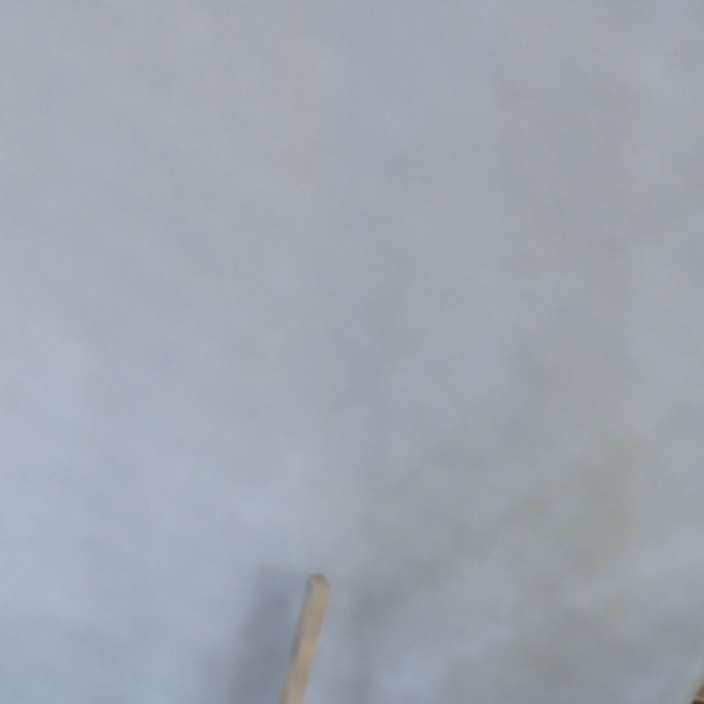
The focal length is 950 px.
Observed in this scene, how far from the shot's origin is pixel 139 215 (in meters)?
0.090

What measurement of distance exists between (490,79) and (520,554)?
5.1 cm

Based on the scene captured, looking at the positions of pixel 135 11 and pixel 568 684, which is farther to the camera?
pixel 568 684

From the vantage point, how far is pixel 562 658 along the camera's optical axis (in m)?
0.112

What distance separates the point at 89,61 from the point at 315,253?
0.027m

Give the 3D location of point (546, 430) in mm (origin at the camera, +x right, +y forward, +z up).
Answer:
(20, 101, -8)

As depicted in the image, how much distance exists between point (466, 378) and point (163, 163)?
3.7 centimetres

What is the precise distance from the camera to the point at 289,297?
94 millimetres

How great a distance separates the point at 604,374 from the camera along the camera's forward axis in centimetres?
10.0

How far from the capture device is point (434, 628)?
0.110m

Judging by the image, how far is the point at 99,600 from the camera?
0.105 metres

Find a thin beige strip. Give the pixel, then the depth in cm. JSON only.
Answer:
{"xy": [301, 650], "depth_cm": 10.6}

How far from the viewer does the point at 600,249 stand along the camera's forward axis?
0.311ft

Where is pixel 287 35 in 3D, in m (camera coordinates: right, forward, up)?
(-0.006, 0.085, 0.029)

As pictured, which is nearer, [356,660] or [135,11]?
[135,11]

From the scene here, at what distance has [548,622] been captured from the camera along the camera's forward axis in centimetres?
11.0
